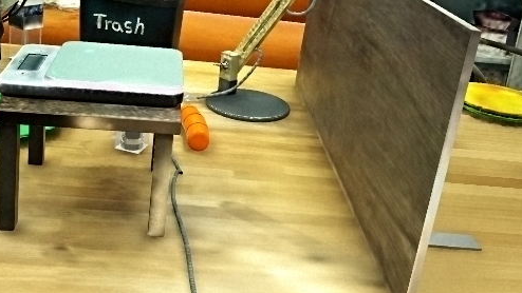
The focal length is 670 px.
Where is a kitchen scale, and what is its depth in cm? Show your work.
Position in the image: (72, 67)
Endpoints: (6, 66), (183, 79)
Size in the image = sqrt((183 - 6)^2 + (79 - 66)^2) = 177 px
Actual size ≈ 19.8 cm
Distance from the camera = focal length * actual size / size in the image = 670 * 19.8 / 177 = 74.9 cm
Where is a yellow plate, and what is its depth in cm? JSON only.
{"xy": [514, 108], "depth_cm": 126.6}
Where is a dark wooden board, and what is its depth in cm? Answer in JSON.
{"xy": [351, 89], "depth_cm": 91.5}
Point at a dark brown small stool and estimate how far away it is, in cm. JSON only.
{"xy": [38, 112], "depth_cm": 67.2}
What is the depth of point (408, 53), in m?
0.712
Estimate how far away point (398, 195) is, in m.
0.688
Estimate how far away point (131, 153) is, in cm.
94.0
